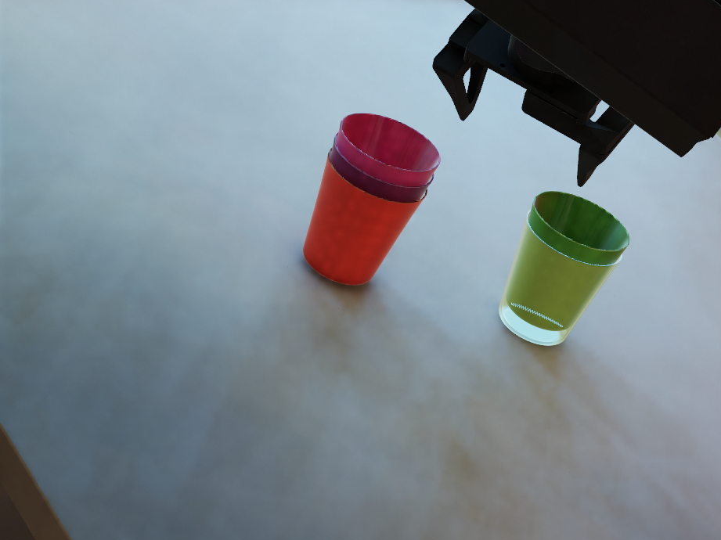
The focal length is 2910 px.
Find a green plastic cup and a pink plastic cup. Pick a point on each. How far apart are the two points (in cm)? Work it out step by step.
Green plastic cup: pixel (567, 221), depth ≈ 220.8 cm
Pink plastic cup: pixel (394, 141), depth ≈ 216.1 cm
Gap in the image plane ≈ 14.3 cm
Depth gap = 220.8 - 216.1 = 4.7 cm
Straight-line distance = √(gap in the image plane² + depth gap²) = √(14.3² + 4.7²) = 15.1 cm
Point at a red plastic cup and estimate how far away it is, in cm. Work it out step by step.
Pixel: (355, 225)
Edge pixels: (314, 207), (395, 241)
Span in pixels = √((395 - 314)² + (241 - 207)²) = 88 px
True span ≈ 6.4 cm
Depth = focal length · true span / span in pixels = 2910 · 6.4 / 88 = 211.6 cm
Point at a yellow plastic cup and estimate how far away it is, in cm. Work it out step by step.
Pixel: (538, 304)
Edge pixels: (511, 266), (589, 304)
Span in pixels = √((589 - 511)² + (304 - 266)²) = 87 px
True span ≈ 6.5 cm
Depth = focal length · true span / span in pixels = 2910 · 6.5 / 87 = 217.4 cm
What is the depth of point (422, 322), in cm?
214.6
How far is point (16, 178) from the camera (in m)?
2.09
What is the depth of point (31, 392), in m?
1.86
